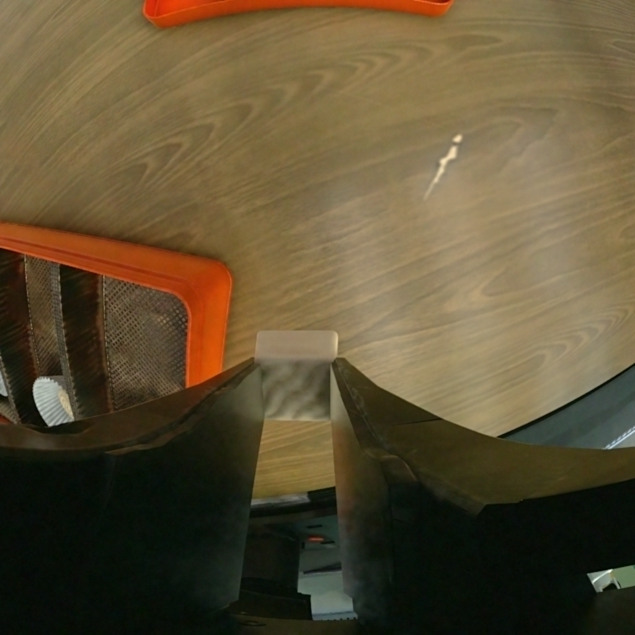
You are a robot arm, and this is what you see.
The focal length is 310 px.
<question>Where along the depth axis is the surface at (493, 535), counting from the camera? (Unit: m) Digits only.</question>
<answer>0.015</answer>
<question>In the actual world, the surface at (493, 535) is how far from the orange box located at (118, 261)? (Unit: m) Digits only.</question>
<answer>0.184</answer>
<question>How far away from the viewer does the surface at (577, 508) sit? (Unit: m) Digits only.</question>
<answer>0.014</answer>
